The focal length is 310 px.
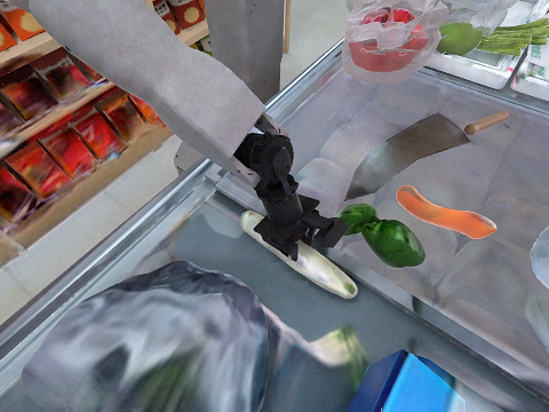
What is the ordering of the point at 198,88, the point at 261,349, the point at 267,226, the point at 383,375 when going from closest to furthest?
the point at 198,88 < the point at 383,375 < the point at 261,349 < the point at 267,226

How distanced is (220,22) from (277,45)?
20.3 cm

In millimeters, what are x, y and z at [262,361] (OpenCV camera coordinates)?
(-19, 225, 459)

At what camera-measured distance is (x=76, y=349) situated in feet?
1.449

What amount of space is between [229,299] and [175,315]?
0.276 feet

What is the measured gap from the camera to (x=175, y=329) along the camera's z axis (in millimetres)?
455

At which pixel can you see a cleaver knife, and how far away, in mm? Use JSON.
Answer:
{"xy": [378, 159], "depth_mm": 755}

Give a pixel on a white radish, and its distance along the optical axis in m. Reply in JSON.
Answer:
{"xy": [315, 270], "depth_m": 0.556}

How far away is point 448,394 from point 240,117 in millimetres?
401

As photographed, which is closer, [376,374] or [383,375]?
[383,375]

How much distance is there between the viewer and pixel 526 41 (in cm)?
87.9

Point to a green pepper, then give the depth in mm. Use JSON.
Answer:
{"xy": [378, 236], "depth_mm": 552}

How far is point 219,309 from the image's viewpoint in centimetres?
47.2

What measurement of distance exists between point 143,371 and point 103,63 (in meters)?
0.402

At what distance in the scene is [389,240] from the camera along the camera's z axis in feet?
1.769

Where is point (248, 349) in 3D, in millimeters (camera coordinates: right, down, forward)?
(-39, 208, 456)

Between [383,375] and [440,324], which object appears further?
[440,324]

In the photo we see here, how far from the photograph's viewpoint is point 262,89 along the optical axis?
106.9 centimetres

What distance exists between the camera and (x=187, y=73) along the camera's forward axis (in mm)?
368

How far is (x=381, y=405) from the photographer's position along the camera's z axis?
360 mm
